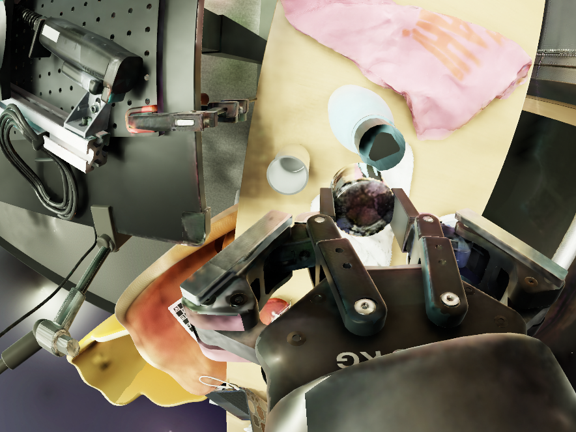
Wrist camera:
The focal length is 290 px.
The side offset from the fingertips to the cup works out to 6.7 centimetres left.
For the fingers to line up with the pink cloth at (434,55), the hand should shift 14.1 centimetres right.
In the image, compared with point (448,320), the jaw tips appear higher.
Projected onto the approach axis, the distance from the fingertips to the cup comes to 28.6 centimetres.
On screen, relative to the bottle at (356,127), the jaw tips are lower.
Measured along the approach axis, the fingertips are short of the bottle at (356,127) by 5.7 centimetres.
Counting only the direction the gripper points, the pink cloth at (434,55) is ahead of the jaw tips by 25.2 centimetres.
